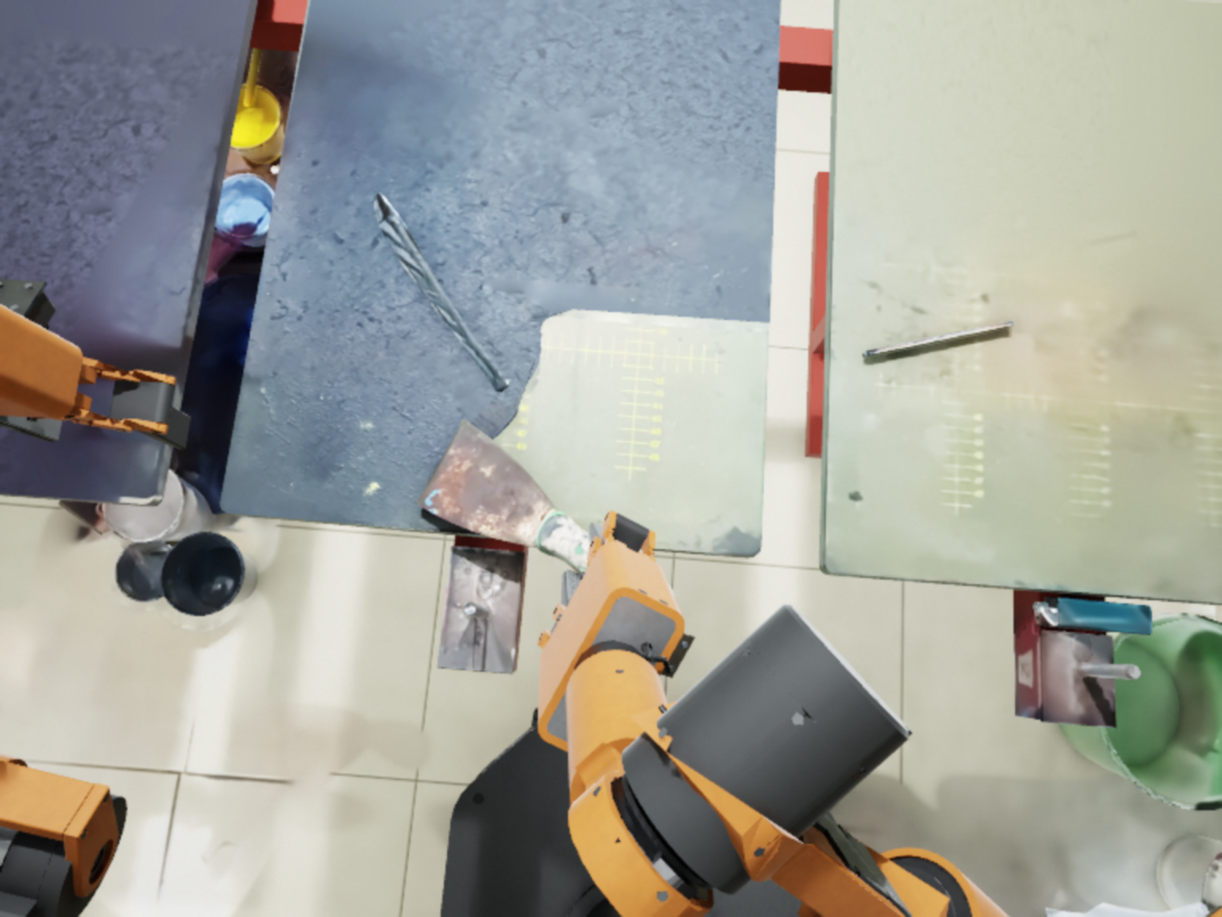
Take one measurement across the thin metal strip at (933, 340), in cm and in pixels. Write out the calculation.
Physical size ≈ 12.1 cm
Endpoints: (862, 355), (1013, 324)
Apparent size = sqrt((1013 - 862)^2 + (355 - 324)^2) = 154 px
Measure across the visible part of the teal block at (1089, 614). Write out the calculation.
Physical size ≈ 8.5 cm
Endpoints: (1034, 610), (1151, 620)
Apparent size = sqrt((1151 - 1034)^2 + (620 - 610)^2) = 117 px
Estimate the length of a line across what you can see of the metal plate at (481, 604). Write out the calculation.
Physical size ≈ 6.3 cm
Endpoints: (445, 601), (523, 609)
Apparent size = sqrt((523 - 445)^2 + (609 - 601)^2) = 78 px
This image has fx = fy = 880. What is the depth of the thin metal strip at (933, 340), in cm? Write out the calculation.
Depth = focal length * physical size / apparent size = 880 * 12.1 / 154 = 69.1 cm
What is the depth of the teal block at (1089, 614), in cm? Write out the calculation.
Depth = focal length * physical size / apparent size = 880 * 8.5 / 117 = 63.9 cm
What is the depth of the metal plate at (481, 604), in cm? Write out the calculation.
Depth = focal length * physical size / apparent size = 880 * 6.3 / 78 = 71.1 cm
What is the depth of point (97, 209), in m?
0.697
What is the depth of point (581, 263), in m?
0.691
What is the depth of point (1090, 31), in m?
0.741
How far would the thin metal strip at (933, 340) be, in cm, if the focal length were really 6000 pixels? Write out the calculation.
Depth = focal length * physical size / apparent size = 6000 * 12.1 / 154 = 471.4 cm
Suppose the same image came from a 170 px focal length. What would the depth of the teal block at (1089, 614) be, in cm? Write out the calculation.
Depth = focal length * physical size / apparent size = 170 * 8.5 / 117 = 12.4 cm
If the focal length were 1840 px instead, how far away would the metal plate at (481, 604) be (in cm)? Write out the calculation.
Depth = focal length * physical size / apparent size = 1840 * 6.3 / 78 = 148.6 cm
